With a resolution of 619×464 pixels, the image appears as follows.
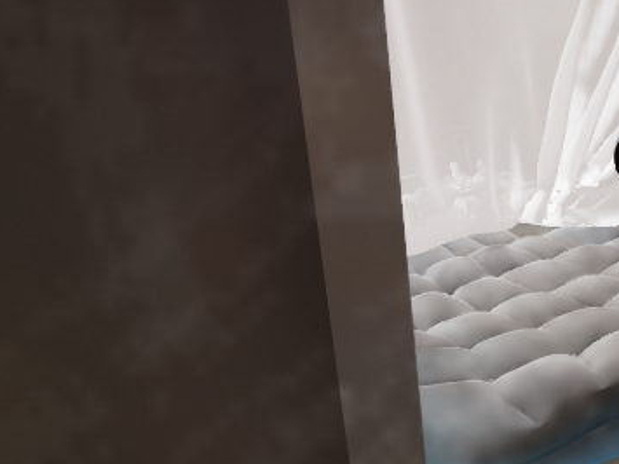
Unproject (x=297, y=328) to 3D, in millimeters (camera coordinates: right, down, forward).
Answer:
(-8, 61, 582)

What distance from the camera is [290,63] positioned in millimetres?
542

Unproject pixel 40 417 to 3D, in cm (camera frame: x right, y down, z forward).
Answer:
(-15.4, 10.6, 52.3)

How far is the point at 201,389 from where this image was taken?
0.56 metres

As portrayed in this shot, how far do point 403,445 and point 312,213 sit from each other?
7.25 inches

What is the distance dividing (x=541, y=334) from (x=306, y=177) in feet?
1.15

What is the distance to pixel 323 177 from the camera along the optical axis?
0.56m

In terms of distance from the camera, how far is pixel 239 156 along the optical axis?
54.1cm

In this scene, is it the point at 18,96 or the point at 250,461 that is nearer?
the point at 18,96

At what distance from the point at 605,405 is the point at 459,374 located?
118 mm

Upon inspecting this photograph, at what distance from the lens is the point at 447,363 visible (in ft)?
2.54

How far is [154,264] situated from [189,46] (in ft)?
0.41

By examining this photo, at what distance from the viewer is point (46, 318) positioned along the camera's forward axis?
513 mm

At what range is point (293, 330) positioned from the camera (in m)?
0.58

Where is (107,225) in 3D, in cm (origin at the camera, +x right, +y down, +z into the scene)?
(-11.3, -0.3, 51.6)

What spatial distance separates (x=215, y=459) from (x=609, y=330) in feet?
1.35

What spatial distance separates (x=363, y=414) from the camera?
0.61 metres

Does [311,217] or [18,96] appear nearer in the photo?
[18,96]

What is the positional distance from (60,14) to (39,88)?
39 mm

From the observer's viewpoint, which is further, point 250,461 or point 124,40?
point 250,461

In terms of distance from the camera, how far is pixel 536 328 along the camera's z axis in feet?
2.80
